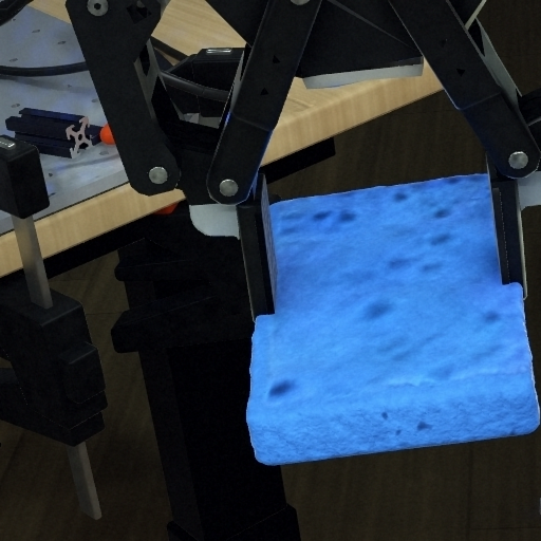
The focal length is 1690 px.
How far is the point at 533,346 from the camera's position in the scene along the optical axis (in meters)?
2.276

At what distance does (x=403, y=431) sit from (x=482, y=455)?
5.521 ft

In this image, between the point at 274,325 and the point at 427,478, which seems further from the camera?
the point at 427,478

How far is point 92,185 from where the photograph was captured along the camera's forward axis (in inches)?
39.70

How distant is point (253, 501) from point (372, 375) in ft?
2.764

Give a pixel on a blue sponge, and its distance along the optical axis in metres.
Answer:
[373, 339], 0.437 metres

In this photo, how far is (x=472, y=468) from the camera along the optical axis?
2051 millimetres

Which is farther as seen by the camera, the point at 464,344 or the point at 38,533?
the point at 38,533

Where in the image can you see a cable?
[34, 73]

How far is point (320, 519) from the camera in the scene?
2005mm

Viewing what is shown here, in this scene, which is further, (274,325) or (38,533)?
(38,533)

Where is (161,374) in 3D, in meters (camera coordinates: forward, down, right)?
(1.188, 0.073, -0.077)

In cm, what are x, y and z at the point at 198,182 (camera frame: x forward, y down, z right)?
(44.0, -2.3, -1.9)

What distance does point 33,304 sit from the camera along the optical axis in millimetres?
982

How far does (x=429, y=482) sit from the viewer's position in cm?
203.9

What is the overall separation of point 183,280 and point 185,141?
2.335 ft

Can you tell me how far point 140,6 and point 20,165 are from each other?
20.14 inches

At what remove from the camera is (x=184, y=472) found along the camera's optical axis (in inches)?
48.10

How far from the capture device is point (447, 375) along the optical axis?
1.368 feet
